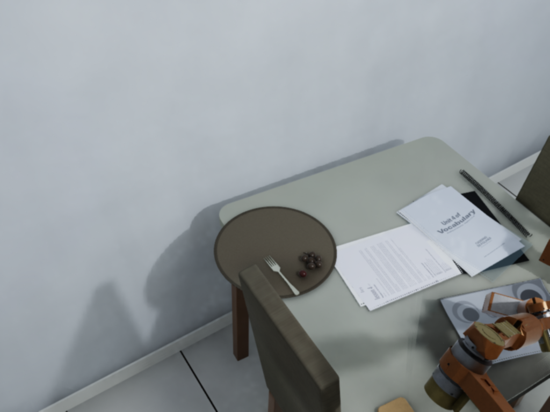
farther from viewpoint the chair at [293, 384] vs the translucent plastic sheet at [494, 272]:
the translucent plastic sheet
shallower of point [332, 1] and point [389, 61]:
point [332, 1]
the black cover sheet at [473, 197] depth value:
1.9 m
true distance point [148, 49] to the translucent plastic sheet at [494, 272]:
1.1 m
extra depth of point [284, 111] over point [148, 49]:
0.4 m
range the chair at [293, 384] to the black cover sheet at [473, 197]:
0.9 m
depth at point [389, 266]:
1.7 m
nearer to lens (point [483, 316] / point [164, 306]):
point [483, 316]
